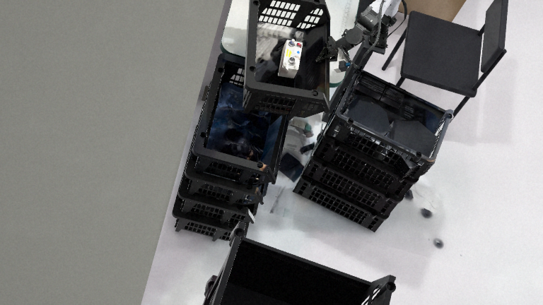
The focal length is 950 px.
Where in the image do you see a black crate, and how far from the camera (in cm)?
[300,101], 348.8 cm

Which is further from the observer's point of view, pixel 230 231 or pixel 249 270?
pixel 230 231

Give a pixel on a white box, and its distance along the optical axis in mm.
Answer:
(290,56), 3641 mm

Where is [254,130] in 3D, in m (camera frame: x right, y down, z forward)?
(-0.069, -0.086, 3.790)

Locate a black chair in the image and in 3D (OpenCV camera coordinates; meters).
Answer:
[456,48], at (0.868, -0.490, 4.462)

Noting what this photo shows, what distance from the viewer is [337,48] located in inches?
142.64

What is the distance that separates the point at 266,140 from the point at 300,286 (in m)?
0.883

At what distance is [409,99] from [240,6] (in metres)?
0.825

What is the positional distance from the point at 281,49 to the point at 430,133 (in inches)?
29.25

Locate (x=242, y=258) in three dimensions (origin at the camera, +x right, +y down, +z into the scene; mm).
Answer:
(-92, 341, 3065)

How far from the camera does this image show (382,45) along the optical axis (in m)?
3.981

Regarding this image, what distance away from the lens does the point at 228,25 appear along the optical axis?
386.6cm

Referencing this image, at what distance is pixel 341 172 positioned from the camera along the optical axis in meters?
4.125

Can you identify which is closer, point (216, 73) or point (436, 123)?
point (216, 73)

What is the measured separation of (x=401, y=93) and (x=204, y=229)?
1.041 meters

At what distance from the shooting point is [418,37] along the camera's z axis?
174.84 inches

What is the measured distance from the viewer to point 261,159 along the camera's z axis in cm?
378.6

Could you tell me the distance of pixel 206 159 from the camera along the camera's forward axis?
142.02 inches

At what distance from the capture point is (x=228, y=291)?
3.124 meters

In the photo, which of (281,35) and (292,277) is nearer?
(292,277)
